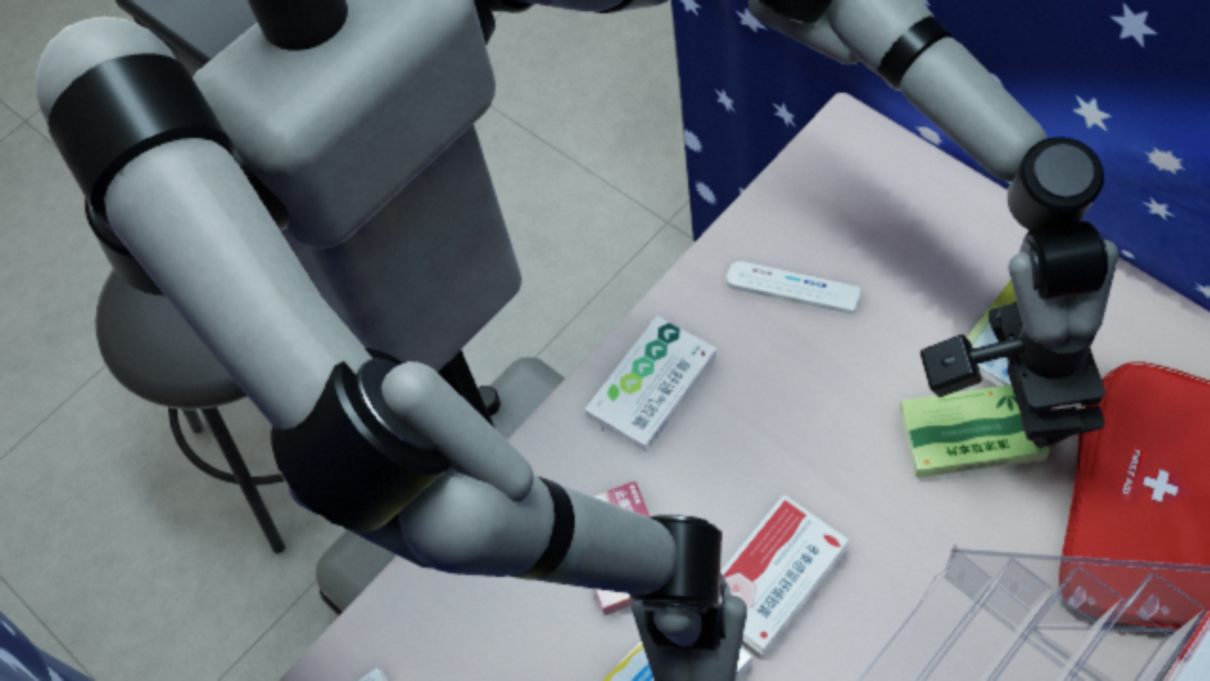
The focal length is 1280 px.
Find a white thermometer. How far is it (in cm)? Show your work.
Pixel: (838, 299)
Edge pixels: (728, 273), (858, 301)
Size in the image = sqrt((858 - 728)**2 + (301 - 273)**2) = 133 px
True size ~ 13.7 cm
Depth = focal length * true size / size in the image = 1280 * 13.7 / 133 = 131.8 cm
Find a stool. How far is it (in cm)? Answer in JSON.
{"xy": [159, 352], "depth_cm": 172.5}
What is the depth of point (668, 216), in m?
2.31
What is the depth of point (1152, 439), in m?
1.18
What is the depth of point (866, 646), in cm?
115.2
